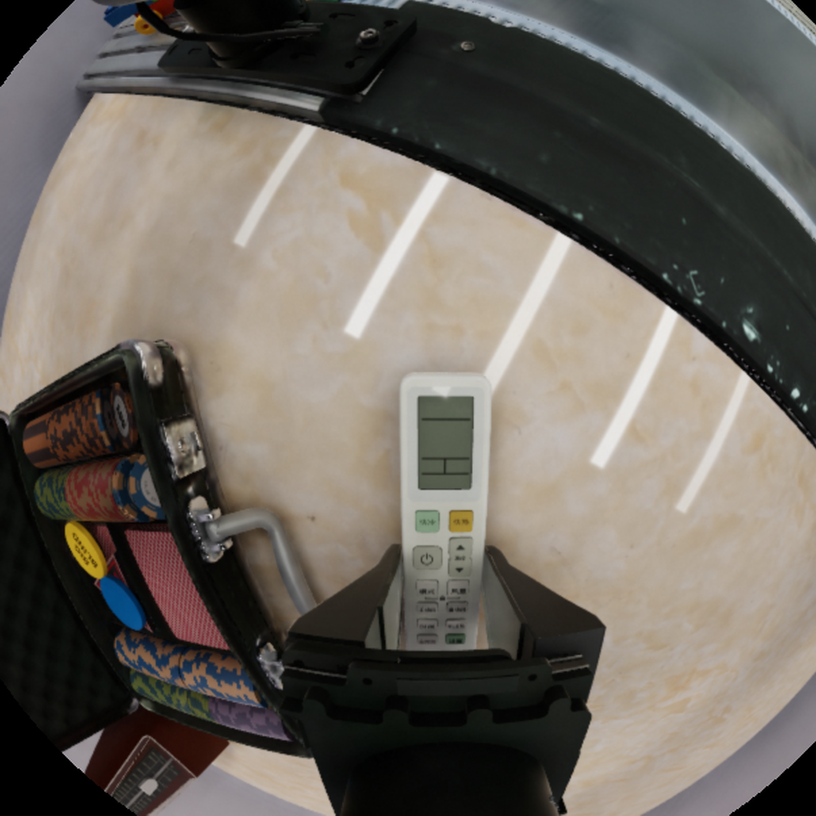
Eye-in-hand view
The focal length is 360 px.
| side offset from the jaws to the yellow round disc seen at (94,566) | left by 26 cm |
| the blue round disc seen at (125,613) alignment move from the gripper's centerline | left by 24 cm, down by 9 cm |
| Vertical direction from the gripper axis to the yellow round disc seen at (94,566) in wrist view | down |
